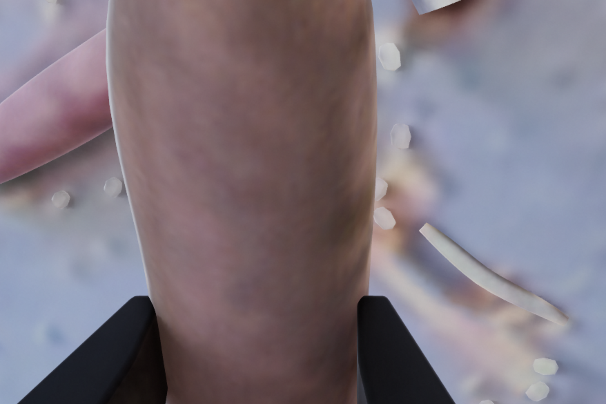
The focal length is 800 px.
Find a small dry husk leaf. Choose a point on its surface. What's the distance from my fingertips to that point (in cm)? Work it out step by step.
Where the fingertips would meet: pixel (273, 311), depth ≈ 10.9 cm
Small dry husk leaf: pixel (451, 253), depth ≈ 28.3 cm
Forward = object depth - fingertip depth = 28.3 - 10.9 = 17.4 cm
Right of the fingertips ≈ 4.6 cm
Down from the fingertips ≈ -0.1 cm
Distance = √(forward² + right² + down²) = √(17.4² + 4.6² + (-0.1)²) = 18.0 cm
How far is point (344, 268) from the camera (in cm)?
9.6
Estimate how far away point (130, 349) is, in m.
0.093
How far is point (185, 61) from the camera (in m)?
0.073
